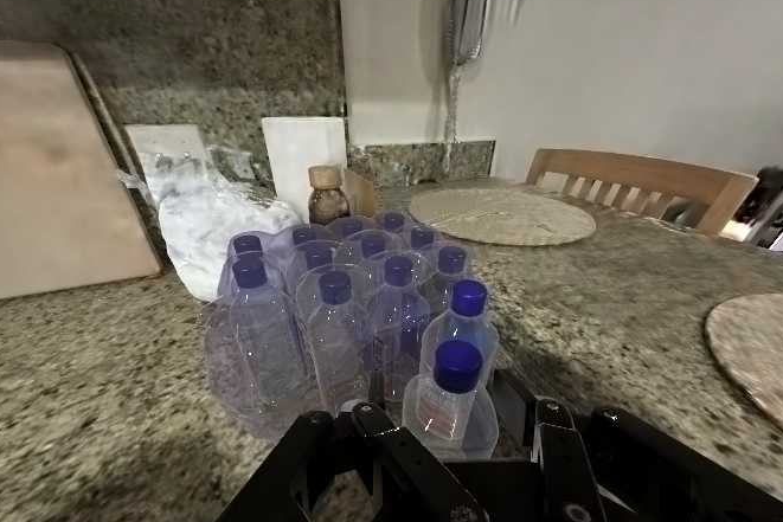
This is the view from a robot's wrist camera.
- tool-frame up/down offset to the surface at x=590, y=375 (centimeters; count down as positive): 3.0
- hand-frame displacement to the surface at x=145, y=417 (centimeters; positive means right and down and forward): -31.0, 11.8, 16.4
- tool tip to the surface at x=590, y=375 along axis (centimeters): 6.9
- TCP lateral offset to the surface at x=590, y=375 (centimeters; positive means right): 14.6
